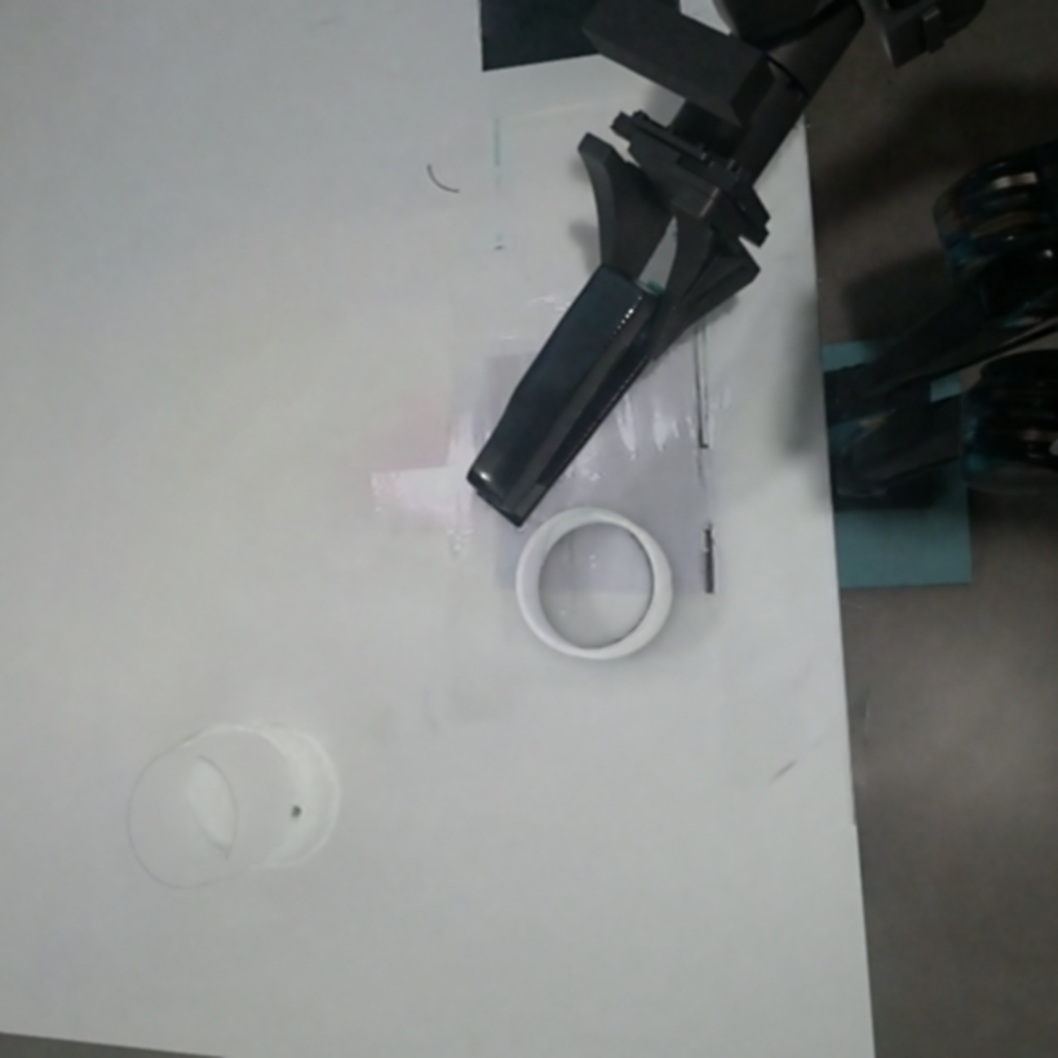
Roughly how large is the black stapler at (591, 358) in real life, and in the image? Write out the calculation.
True span ≈ 15.7 cm
Edge pixels: (488, 504), (648, 279)
Span in pixels = √((648 − 488)² + (504 − 279)²) = 276 px
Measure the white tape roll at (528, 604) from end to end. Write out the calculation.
True span ≈ 10.0 cm
Edge pixels: (516, 582), (671, 582)
Span in pixels = 671 − 516 = 155 px
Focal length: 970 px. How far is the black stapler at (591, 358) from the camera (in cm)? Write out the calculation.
Depth = focal length × true span / span in pixels = 970 × 15.7 / 276 = 55.2 cm
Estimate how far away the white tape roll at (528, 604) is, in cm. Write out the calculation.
Depth = focal length × true span / span in pixels = 970 × 10.0 / 155 = 62.6 cm
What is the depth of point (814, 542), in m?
0.609
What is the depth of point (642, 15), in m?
0.448
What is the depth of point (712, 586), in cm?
62.4
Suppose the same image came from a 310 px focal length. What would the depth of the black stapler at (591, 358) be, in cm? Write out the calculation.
Depth = focal length × true span / span in pixels = 310 × 15.7 / 276 = 17.6 cm
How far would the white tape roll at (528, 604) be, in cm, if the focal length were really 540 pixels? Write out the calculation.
Depth = focal length × true span / span in pixels = 540 × 10.0 / 155 = 34.8 cm
